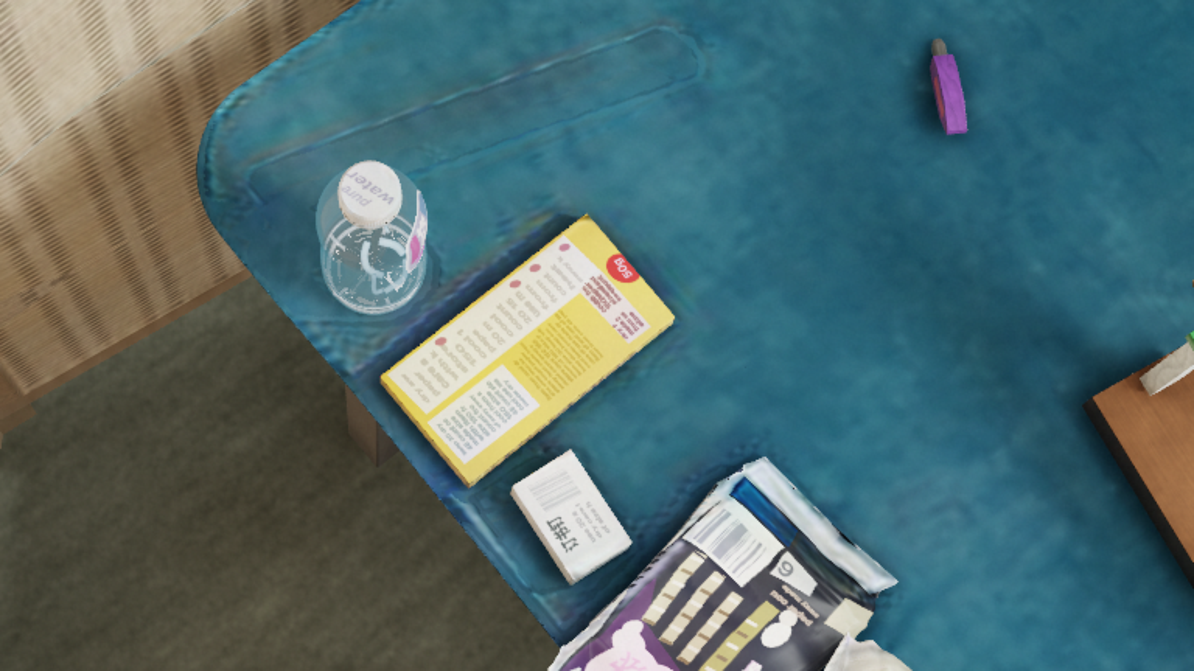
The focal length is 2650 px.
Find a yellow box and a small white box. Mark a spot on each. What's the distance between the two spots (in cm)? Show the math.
Yellow box: pixel (509, 359), depth ≈ 150.3 cm
Small white box: pixel (580, 535), depth ≈ 147.6 cm
Offset in the image plane ≈ 10.6 cm
Depth offset = 150.3 - 147.6 = 2.7 cm
Distance = √(offset in the image plane² + depth offset²) = √(10.6² + 2.7²) = 10.9 cm
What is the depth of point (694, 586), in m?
1.48
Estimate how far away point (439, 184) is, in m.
1.54
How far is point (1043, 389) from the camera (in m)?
1.54
